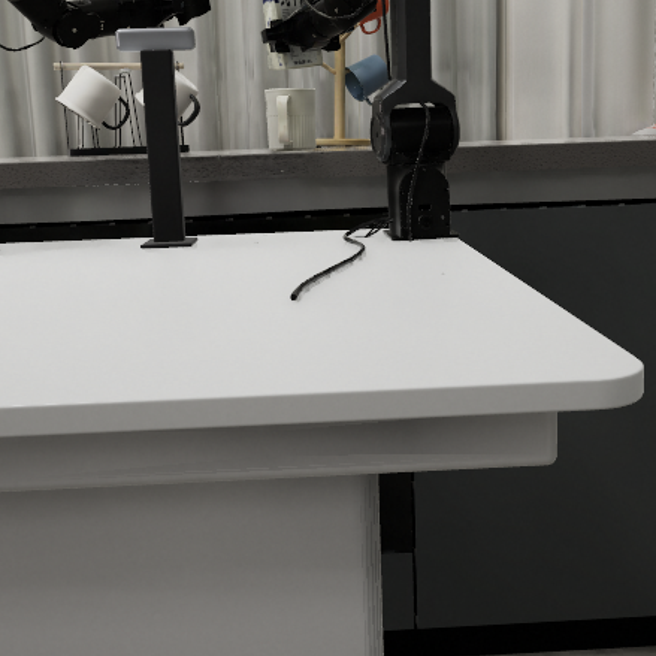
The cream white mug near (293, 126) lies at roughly 1.3 metres from the camera.
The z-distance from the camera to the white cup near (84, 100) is 1.6 metres.
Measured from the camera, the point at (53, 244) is 1.1 metres away.
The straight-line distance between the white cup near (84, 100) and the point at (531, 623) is 1.2 metres.
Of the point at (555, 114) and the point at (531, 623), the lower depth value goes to the point at (531, 623).
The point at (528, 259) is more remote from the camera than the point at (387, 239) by 0.3 metres.
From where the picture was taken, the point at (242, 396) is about 0.4 metres away.
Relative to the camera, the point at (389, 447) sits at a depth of 0.5 metres.
